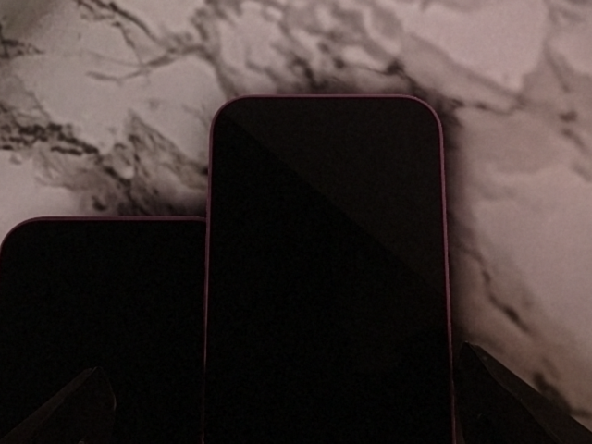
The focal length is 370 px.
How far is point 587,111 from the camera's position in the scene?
11.5cm

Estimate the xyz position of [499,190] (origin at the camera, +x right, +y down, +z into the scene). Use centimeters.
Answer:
(6.6, -1.0, 11.7)

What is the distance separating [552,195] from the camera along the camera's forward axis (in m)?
0.114

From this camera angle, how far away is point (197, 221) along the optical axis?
0.117 m

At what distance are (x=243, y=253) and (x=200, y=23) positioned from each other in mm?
94

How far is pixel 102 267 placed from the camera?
11.5 cm

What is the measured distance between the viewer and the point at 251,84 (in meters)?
0.135

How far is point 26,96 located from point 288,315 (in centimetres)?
13.7

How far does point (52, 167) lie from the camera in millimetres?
143

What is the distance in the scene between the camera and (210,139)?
113 millimetres

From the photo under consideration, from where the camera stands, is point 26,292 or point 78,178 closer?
point 26,292

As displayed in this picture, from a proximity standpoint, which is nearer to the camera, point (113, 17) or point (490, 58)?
point (490, 58)

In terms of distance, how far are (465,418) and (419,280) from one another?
36mm

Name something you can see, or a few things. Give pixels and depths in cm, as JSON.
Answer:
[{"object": "phone", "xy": [304, 193], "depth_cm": 11.0}]

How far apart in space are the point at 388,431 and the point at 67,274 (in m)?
0.105

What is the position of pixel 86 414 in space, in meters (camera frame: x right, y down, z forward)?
(-0.045, 0.042, 0.081)

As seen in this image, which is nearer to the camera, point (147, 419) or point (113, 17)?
point (147, 419)

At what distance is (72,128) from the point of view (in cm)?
14.4
